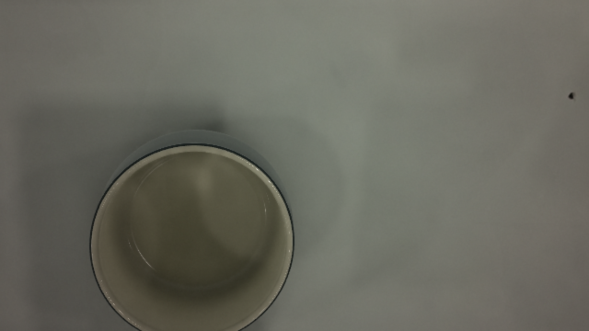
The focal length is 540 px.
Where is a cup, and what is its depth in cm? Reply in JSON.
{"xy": [196, 193], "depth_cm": 29.1}
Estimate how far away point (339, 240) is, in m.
0.311
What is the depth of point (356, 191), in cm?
31.2
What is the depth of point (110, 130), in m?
0.289
